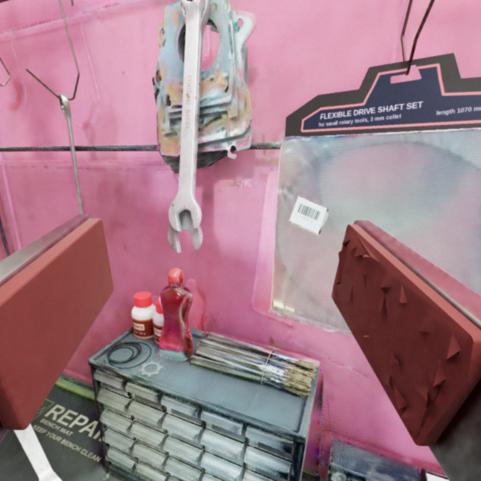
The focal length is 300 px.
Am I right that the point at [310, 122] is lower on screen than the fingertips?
no
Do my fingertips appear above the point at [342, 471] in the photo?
yes
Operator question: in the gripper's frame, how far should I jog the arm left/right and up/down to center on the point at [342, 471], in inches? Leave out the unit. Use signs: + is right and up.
+6.3, -15.0
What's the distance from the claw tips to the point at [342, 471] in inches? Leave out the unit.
17.4
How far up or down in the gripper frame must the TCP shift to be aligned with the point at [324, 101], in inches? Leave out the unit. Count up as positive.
+1.7
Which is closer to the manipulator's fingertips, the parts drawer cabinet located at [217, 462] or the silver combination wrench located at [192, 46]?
silver combination wrench
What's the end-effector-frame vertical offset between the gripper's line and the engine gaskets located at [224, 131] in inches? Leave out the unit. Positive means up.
+0.6
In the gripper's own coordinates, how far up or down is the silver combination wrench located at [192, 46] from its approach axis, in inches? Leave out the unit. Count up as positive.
+3.6
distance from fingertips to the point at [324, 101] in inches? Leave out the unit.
11.7
